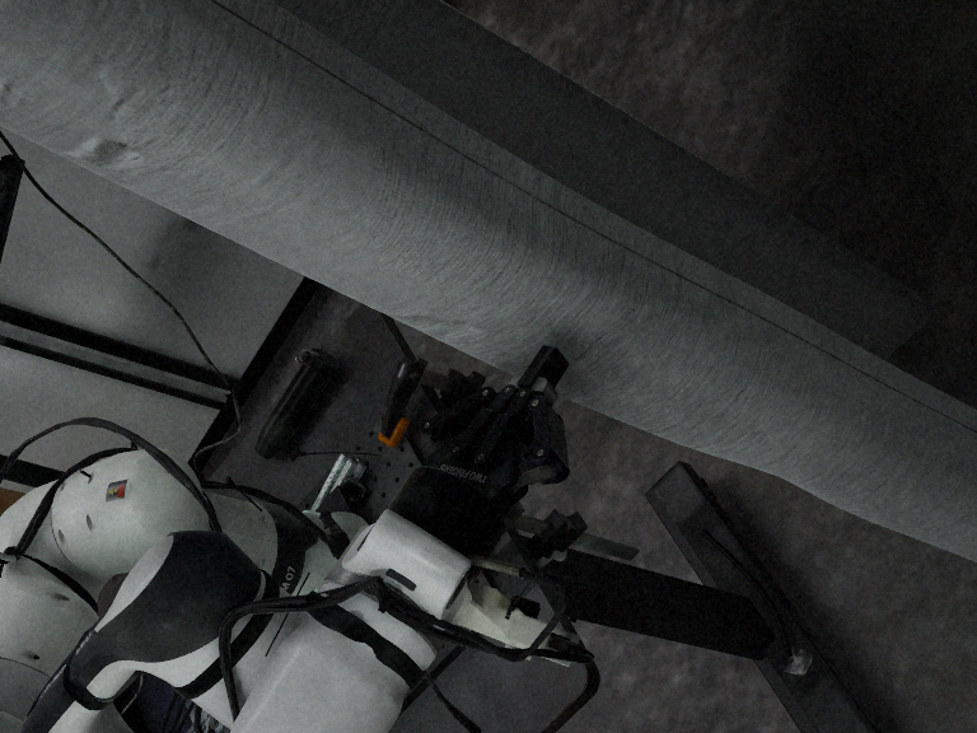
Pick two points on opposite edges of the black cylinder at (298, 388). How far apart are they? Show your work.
Physical span ≈ 15.3 cm
Edges: (256, 452), (324, 351)
Apparent span = sqrt((324 - 256)^2 + (452 - 351)^2) = 122 px
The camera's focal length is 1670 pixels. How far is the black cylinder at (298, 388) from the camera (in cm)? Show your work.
Depth = focal length * physical span / apparent span = 1670 * 15.3 / 122 = 209.4 cm
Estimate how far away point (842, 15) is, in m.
2.723
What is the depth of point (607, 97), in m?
3.024
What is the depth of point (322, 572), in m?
1.801
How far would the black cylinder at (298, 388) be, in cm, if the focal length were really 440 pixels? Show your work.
Depth = focal length * physical span / apparent span = 440 * 15.3 / 122 = 55.2 cm
